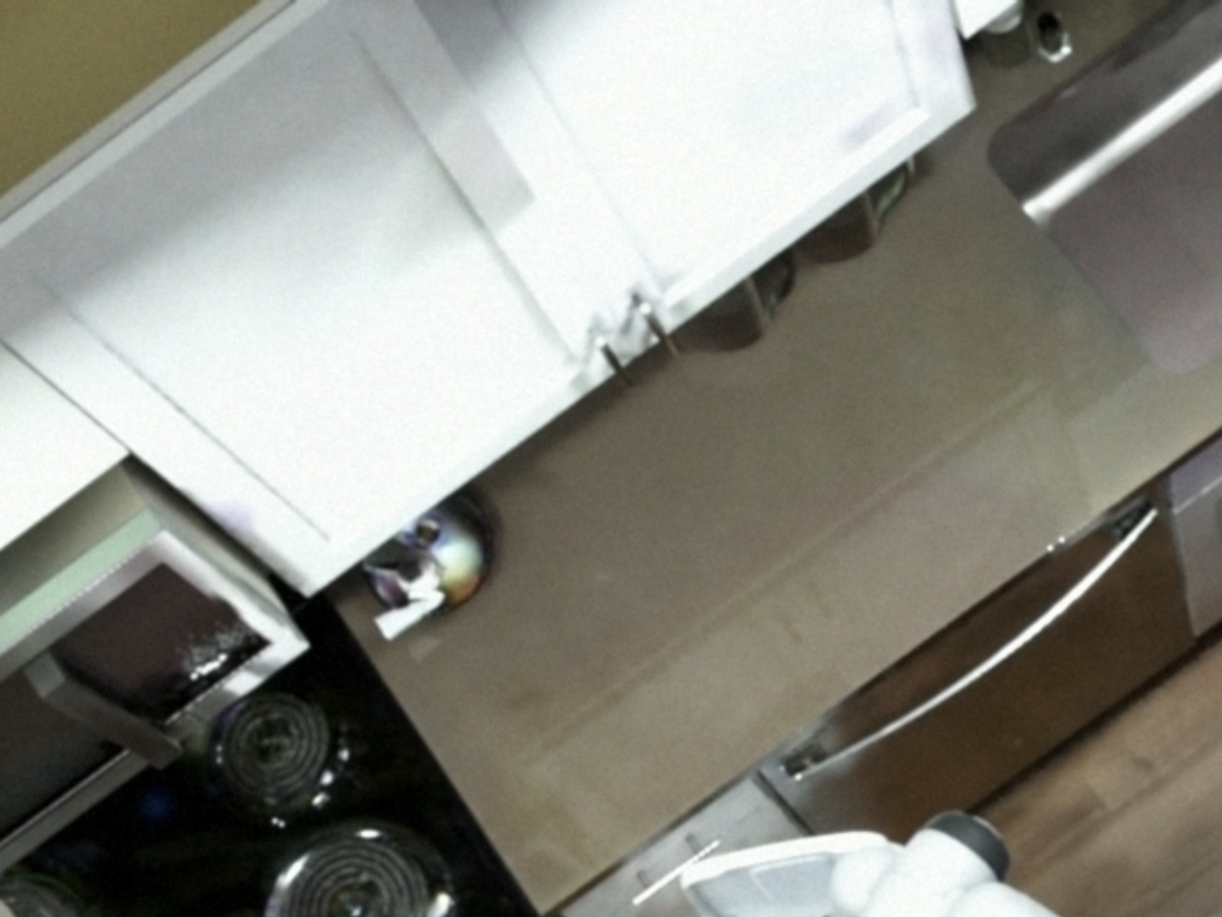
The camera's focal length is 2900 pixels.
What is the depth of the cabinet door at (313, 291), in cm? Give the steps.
Actual size ≈ 45.9 cm
Edges: (105, 426), (515, 161)
Size in pixels = sqrt((515 - 105)^2 + (426 - 161)^2) = 488 px
Distance from the camera = focal length * actual size / size in pixels = 2900 * 45.9 / 488 = 272.8 cm
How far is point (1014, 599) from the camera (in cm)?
359.2
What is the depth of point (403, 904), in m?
3.628
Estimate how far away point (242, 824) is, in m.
3.684
